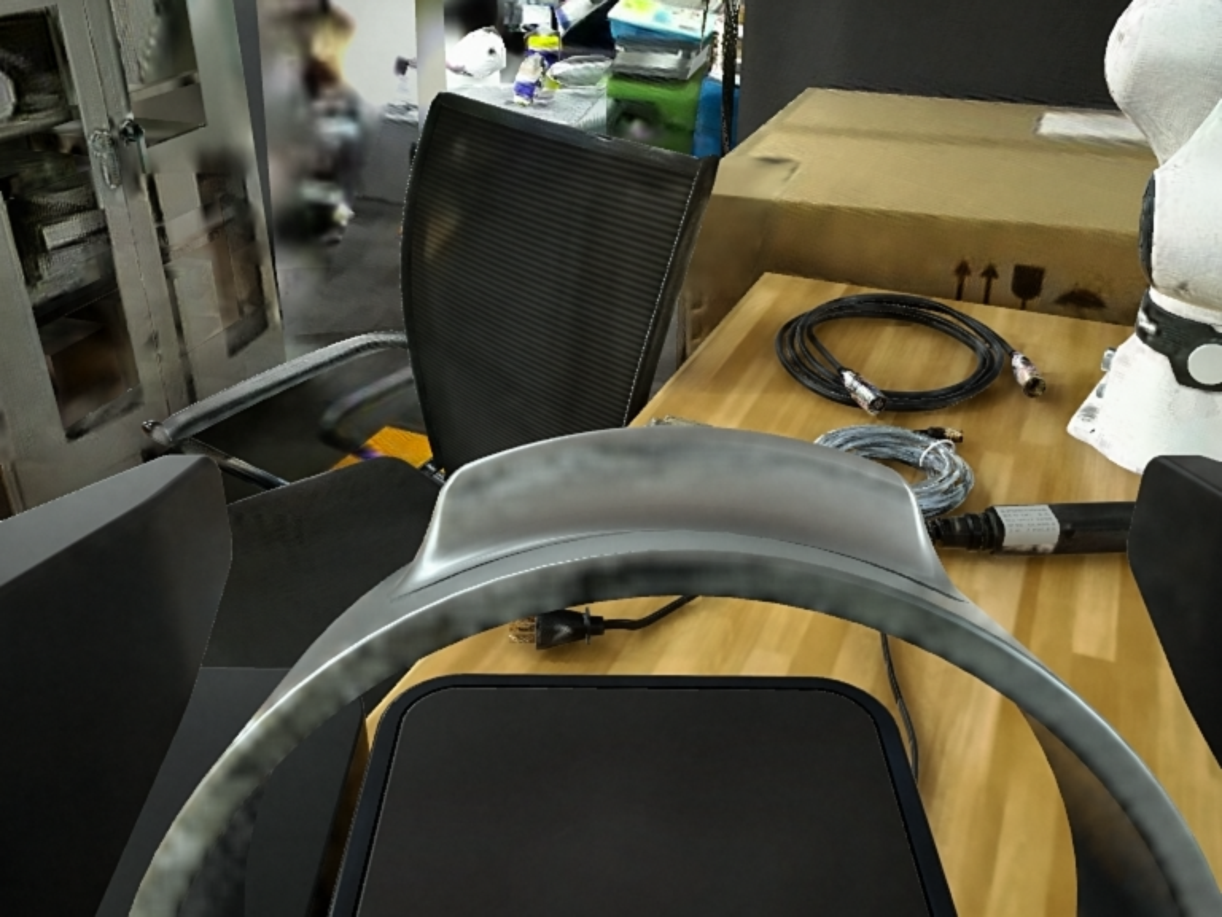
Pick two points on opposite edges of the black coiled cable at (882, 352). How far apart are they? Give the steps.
Real size ≈ 24.6 cm
Endpoints: (779, 360), (1008, 344)
Size in the image = √((1008 - 779)² + (360 - 344)²) = 230 px
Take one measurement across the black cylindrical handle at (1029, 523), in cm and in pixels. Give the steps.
Real size ≈ 3.9 cm
Endpoints: (1029, 504), (1031, 555)
Size in the image = √((1031 - 1029)² + (555 - 504)²) = 51 px
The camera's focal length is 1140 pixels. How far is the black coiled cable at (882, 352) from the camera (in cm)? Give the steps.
Distance from the camera = focal length × real size / size in the image = 1140 × 24.6 / 230 = 121.9 cm
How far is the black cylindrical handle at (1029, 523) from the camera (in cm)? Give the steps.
Distance from the camera = focal length × real size / size in the image = 1140 × 3.9 / 51 = 87.2 cm
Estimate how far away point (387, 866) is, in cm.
22.5
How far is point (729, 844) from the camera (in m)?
0.230
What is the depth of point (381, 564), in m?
1.258
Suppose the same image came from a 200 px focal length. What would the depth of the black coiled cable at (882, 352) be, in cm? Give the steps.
Distance from the camera = focal length × real size / size in the image = 200 × 24.6 / 230 = 21.4 cm
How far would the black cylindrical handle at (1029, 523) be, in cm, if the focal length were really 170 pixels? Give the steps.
Distance from the camera = focal length × real size / size in the image = 170 × 3.9 / 51 = 13.0 cm
